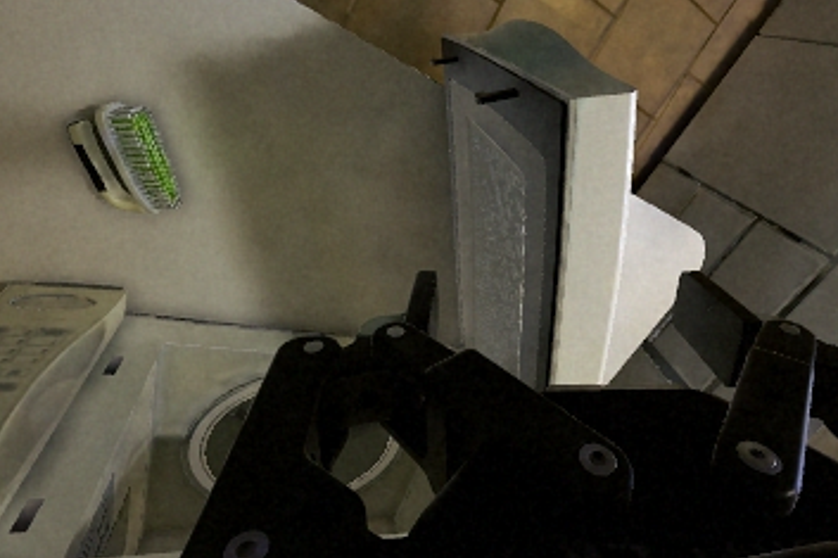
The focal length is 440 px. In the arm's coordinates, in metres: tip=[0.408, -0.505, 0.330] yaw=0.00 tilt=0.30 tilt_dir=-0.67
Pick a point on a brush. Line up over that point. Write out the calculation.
Brush: at (160, 188)
Spot straight below the gripper: (413, 87)
Offset right in the picture ≈ -0.248 m
Offset up in the picture ≈ -0.079 m
Picture right, in the arm's axes = (cos(yaw), sin(yaw)) = (cos(0.00), sin(0.00)) = (1.000, 0.000)
Picture up, in the arm's axes = (-sin(yaw), cos(yaw)) = (0.000, 1.000)
Move = offset right × picture right + offset up × picture up = -0.248 × (1.000, 0.000) + (-0.079) × (0.000, 1.000) = (-0.248, -0.079) m
Target = tip + move = (0.408, -0.505) + (-0.248, -0.079) = (0.160, -0.584) m
Distance to move = √((-0.248)² + (-0.079)²) = 0.260 m
Lined up before the move (within 0.02 m)? 0.260 ≥ 0.02, so no
